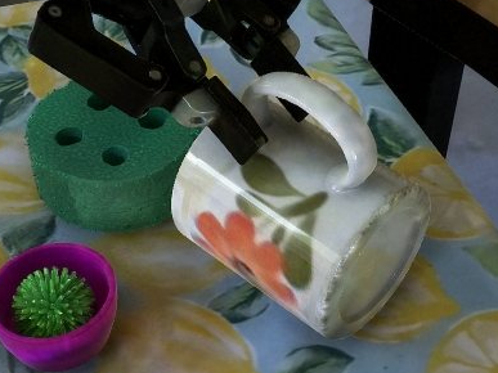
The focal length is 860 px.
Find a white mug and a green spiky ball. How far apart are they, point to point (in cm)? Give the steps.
White mug: pixel (328, 201), depth: about 37.4 cm
Green spiky ball: pixel (58, 309), depth: about 39.2 cm
Gap in the image plane: about 13.2 cm
Depth gap = 39.2 - 37.4 = 1.8 cm
Total distance = sqrt(gap in the image plane^2 + depth gap^2) = sqrt(13.2^2 + 1.8^2) = 13.3 cm
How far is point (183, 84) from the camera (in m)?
0.366
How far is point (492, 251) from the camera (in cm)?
46.2
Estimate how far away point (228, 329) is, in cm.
42.2
